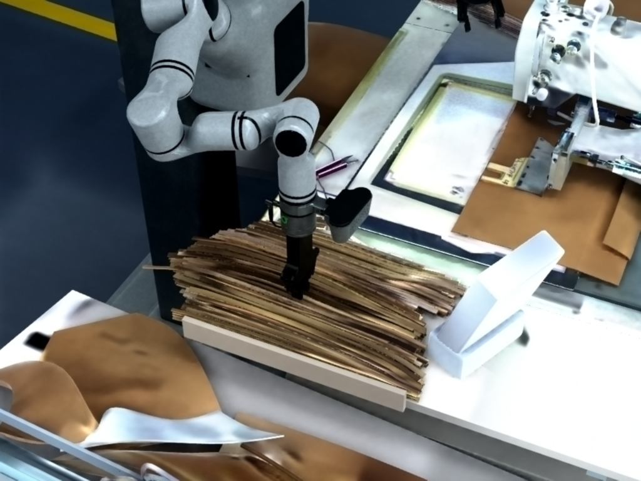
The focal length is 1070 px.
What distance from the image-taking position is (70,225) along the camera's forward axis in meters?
3.326

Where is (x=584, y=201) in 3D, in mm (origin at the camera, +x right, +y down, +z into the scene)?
(481, -71, 1946)

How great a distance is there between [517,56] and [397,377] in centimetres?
68.4

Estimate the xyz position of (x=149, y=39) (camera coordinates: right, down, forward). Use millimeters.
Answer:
(-324, -381, 2022)

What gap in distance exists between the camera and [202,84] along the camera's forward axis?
2.004 metres

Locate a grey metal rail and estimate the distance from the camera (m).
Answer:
(96,460), 1.484 m

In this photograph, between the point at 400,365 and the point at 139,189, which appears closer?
the point at 400,365

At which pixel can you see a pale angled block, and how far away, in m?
(512, 277), 1.532 m

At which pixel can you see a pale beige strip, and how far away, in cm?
(365, 320), 174.8 cm

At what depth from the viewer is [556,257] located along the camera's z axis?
5.147 ft

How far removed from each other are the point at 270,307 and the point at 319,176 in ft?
1.195

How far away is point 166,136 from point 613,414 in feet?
2.617

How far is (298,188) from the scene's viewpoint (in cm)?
159.9

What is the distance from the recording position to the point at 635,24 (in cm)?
192.1

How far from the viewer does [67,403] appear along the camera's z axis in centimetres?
161.4

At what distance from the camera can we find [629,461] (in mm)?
1570

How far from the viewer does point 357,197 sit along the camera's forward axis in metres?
1.630

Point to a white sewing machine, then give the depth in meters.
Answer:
[611, 44], 1.881 meters

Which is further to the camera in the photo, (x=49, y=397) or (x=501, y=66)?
(x=501, y=66)

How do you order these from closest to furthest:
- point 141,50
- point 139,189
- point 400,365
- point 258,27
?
point 400,365
point 258,27
point 141,50
point 139,189

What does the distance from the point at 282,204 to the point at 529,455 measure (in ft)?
1.880
